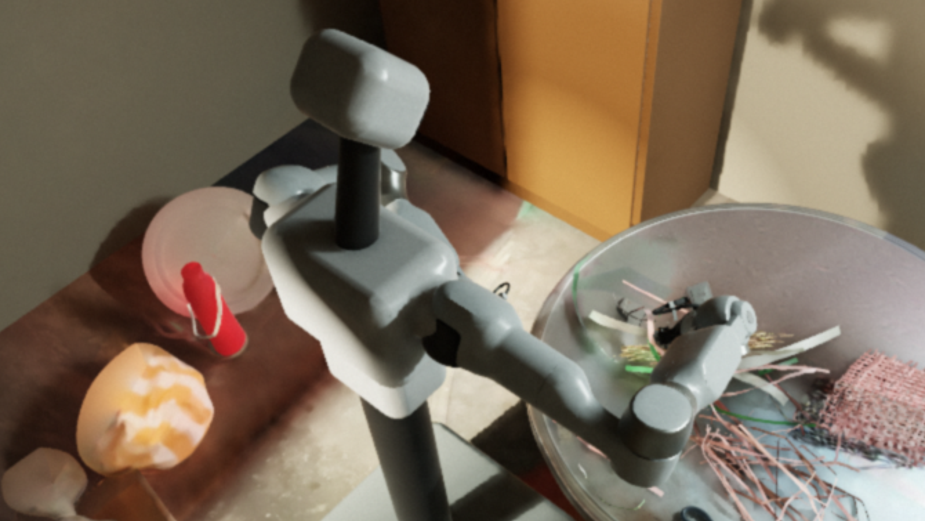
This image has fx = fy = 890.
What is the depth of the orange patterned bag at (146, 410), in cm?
292.8
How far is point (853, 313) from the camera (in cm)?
199.4
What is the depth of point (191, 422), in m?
2.81
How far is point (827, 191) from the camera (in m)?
3.05
